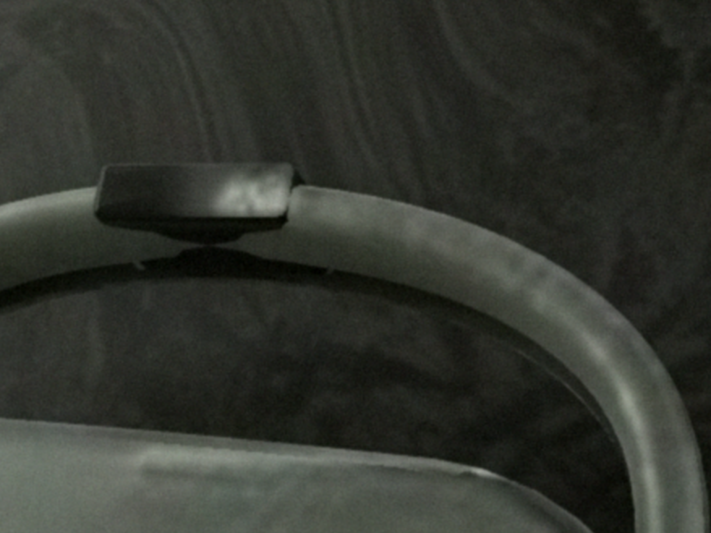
What's the range from the camera to the spot at pixel column 318, row 460? Spell it out.
=> two hundred twenty-one millimetres
Please tell me the depth of the spot at pixel column 616, row 503 as seen from the camera. Spell it out.
=> two hundred ninety-five millimetres
Say the depth of the spot at pixel column 240, row 362. Spell it out.
=> three hundred thirty-five millimetres
Depth check: which is nearer the camera, the spot at pixel column 10, row 331 or the spot at pixel column 46, row 272?
=> the spot at pixel column 46, row 272
How far does the camera sit from the spot at pixel column 460, row 149? Spell it out.
=> three hundred forty-six millimetres
What's the camera depth reading for the spot at pixel column 240, row 481? Spell it out.
=> two hundred nineteen millimetres
